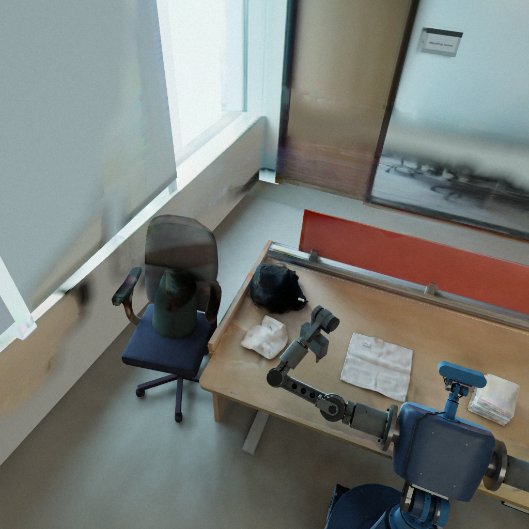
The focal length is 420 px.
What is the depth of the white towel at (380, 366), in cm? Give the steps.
Actual size ≈ 31.0 cm
Edges: (346, 355), (410, 377)
Apparent size = √((410 - 346)² + (377 - 355)²) = 68 px
Distance = focal length · actual size / apparent size = 420 · 31.0 / 68 = 191.5 cm
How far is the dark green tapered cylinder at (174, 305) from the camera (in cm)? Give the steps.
Actual size ≈ 39.1 cm
Edges: (174, 338), (175, 269)
Apparent size = √((175 - 174)² + (338 - 269)²) = 69 px
Distance = focal length · actual size / apparent size = 420 · 39.1 / 69 = 238.0 cm
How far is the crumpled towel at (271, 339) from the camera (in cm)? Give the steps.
Actual size ≈ 20.0 cm
Edges: (250, 328), (284, 346)
Apparent size = √((284 - 250)² + (346 - 328)²) = 38 px
Distance = focal length · actual size / apparent size = 420 · 20.0 / 38 = 221.1 cm
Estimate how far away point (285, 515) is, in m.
2.24
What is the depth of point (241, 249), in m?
3.75
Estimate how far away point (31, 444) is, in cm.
245.1
